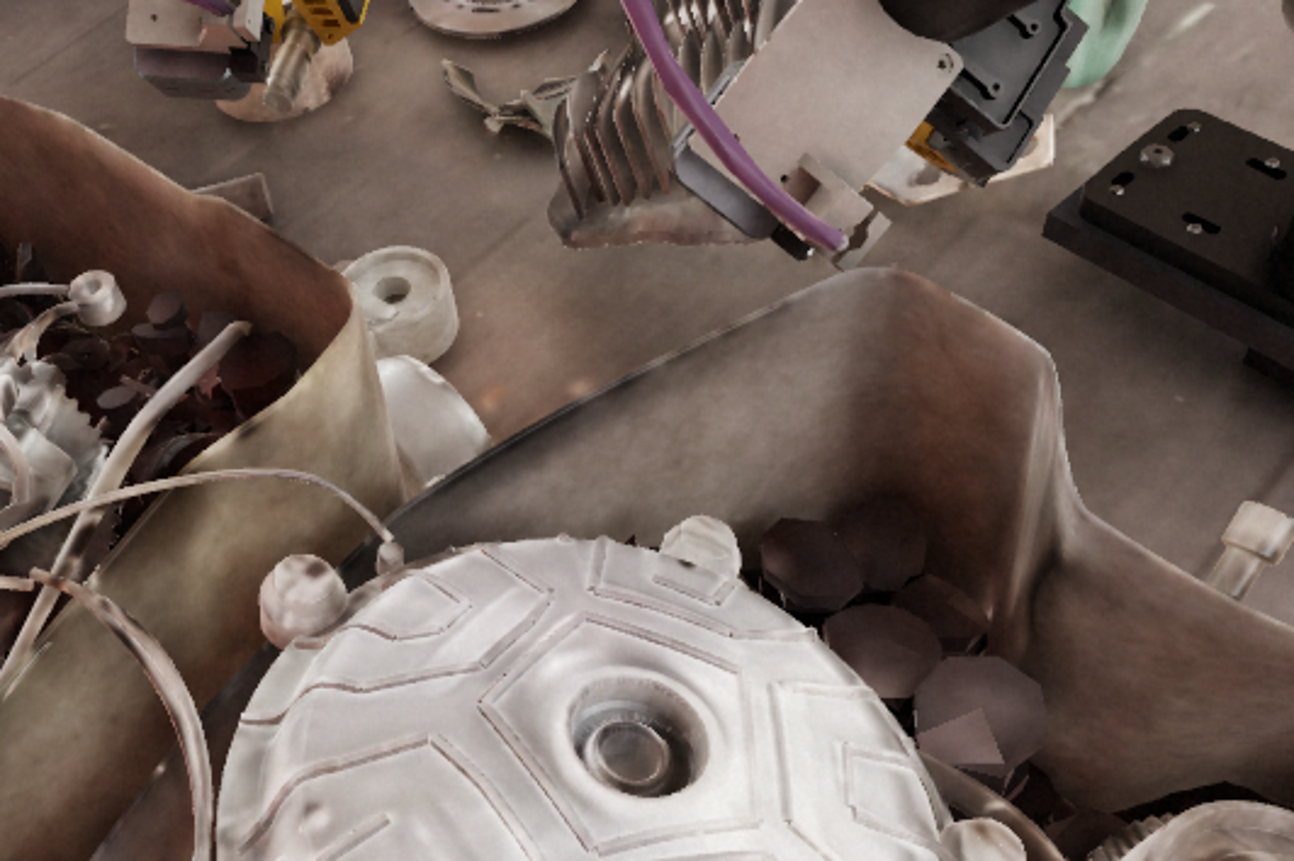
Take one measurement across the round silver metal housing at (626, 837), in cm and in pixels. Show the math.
Physical size ≈ 19.3 cm
Endpoints: (217, 837), (1019, 837)
Apparent size = 1019 - 217 = 802 px
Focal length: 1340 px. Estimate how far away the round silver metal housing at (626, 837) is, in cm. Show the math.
Distance = focal length · physical size / apparent size = 1340 · 19.3 / 802 = 32.2 cm
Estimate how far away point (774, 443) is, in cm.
42.2
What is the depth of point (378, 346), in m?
0.566
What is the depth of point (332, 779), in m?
0.296
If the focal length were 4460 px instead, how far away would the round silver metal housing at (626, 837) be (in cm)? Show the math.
Distance = focal length · physical size / apparent size = 4460 · 19.3 / 802 = 107.3 cm
